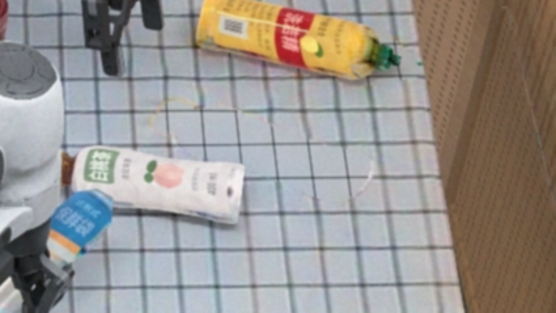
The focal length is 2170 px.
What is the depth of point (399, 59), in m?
2.437
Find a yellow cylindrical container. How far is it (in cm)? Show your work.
Position in the image: (347, 53)
Edge pixels: (200, 16), (377, 56)
Apparent size = √((377 - 200)² + (56 - 16)²) = 181 px
Real size ≈ 20.3 cm
Depth = focal length · real size / apparent size = 2170 · 20.3 / 181 = 243.4 cm
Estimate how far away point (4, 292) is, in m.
2.070
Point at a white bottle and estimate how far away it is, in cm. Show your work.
Position in the image: (115, 172)
Edge pixels: (147, 208), (155, 155)
Apparent size = √((155 - 147)² + (208 - 155)²) = 54 px
Real size ≈ 5.6 cm
Depth = focal length · real size / apparent size = 2170 · 5.6 / 54 = 225.0 cm
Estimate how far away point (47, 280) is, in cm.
201.6
